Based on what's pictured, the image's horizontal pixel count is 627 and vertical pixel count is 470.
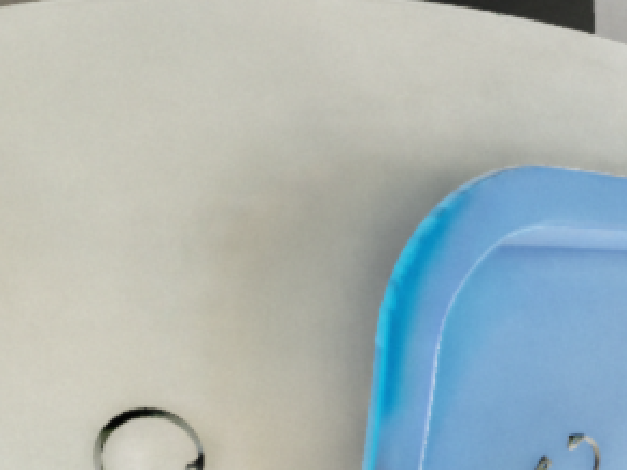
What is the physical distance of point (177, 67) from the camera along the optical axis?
0.15 metres

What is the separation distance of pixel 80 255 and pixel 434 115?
11.5 centimetres

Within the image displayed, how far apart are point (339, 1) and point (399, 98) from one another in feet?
0.11

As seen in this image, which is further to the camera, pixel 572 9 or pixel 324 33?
pixel 572 9

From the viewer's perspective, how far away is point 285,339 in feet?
0.53

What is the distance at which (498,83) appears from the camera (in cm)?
17.3

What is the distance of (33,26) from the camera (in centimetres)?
14.0

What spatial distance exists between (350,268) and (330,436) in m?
0.05

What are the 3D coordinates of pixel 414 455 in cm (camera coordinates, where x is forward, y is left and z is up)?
(13.4, -2.8, -5.6)

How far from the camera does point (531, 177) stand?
13.8 centimetres

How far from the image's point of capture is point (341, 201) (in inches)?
6.42

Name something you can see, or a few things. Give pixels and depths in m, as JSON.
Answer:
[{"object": "ring", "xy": [113, 423], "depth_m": 0.150}]

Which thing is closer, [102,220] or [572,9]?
[102,220]

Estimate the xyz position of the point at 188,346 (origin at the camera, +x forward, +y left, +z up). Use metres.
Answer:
(0.155, 0.036, -0.032)

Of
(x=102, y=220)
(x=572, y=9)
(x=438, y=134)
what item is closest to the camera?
(x=102, y=220)

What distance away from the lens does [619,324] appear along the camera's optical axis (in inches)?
7.37

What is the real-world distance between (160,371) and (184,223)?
0.04m

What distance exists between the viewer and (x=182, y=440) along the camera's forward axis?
156mm
